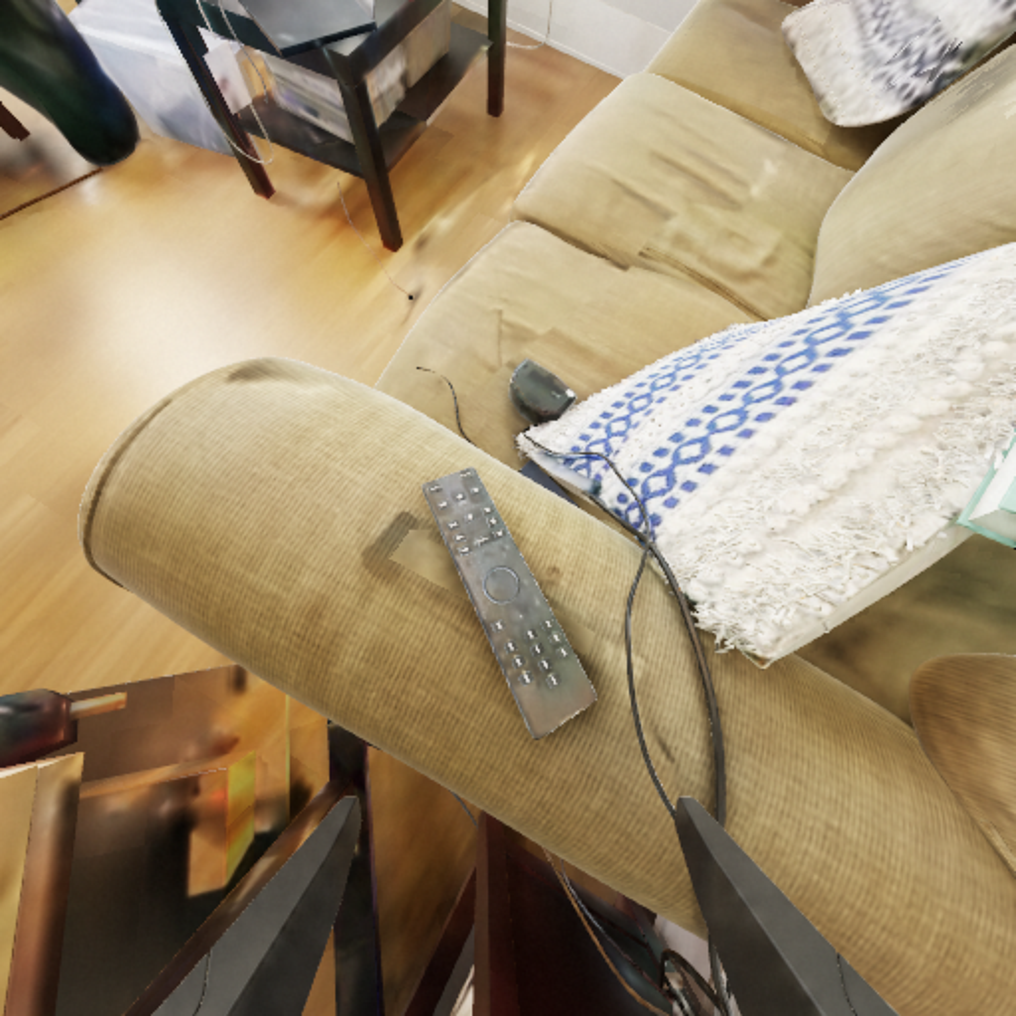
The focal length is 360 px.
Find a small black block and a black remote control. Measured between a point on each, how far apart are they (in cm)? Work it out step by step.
Small black block: at (536, 395), depth: about 48.5 cm
Black remote control: at (473, 532), depth: about 23.8 cm
Gap in the image plane: about 17.9 cm
Depth gap = 48.5 - 23.8 = 24.7 cm
Distance = sqrt(gap in the image plane^2 + depth gap^2) = sqrt(17.9^2 + 24.7^2) = 30.5 cm
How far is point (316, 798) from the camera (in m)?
0.64
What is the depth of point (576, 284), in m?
0.64
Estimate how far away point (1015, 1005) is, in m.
0.20
